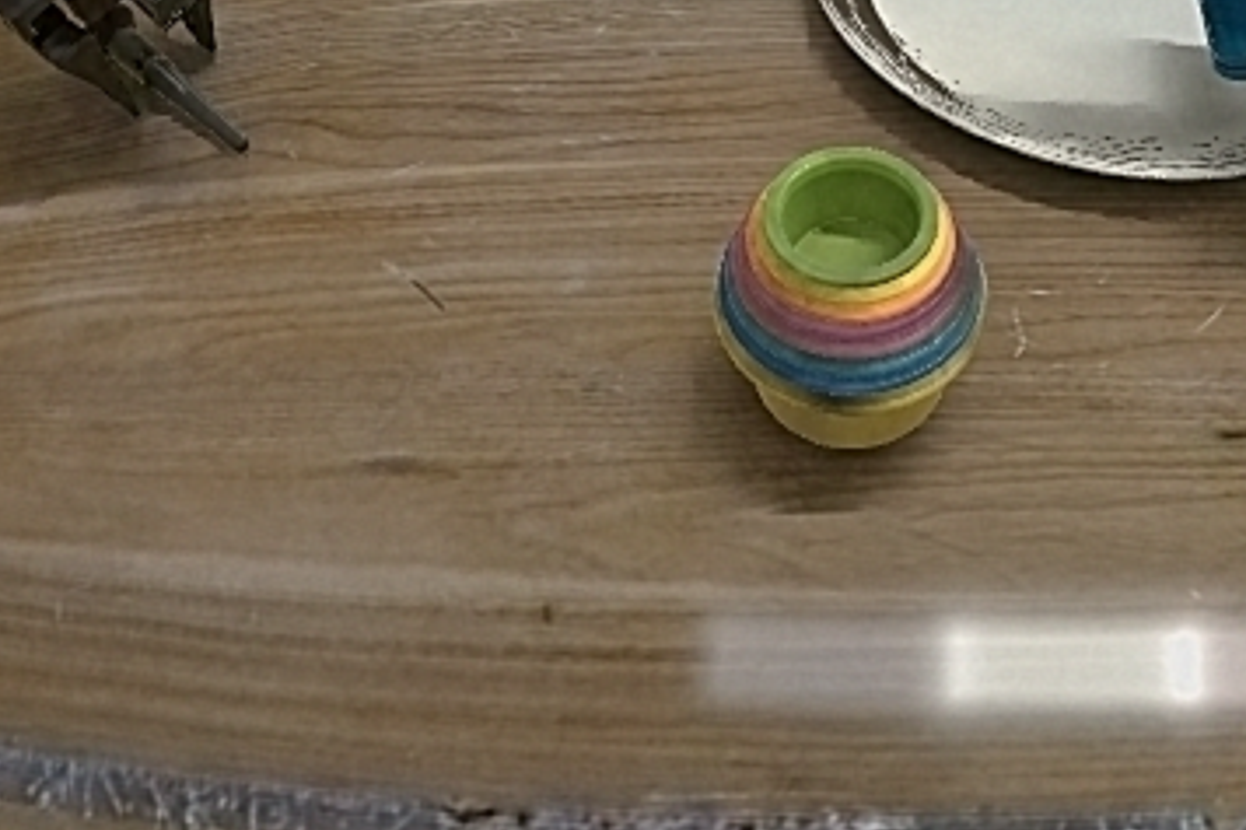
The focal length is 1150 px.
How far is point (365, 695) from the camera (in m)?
0.356
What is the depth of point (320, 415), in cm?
40.7
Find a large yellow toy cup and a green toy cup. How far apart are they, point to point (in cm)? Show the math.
Large yellow toy cup: at (831, 422), depth ≈ 35.3 cm
Green toy cup: at (862, 208), depth ≈ 34.4 cm
Offset in the image plane ≈ 6.6 cm
Depth offset = 35.3 - 34.4 = 0.9 cm
Total distance = √(offset in the image plane² + depth offset²) = √(6.6² + 0.9²) = 6.7 cm
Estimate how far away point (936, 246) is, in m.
0.313
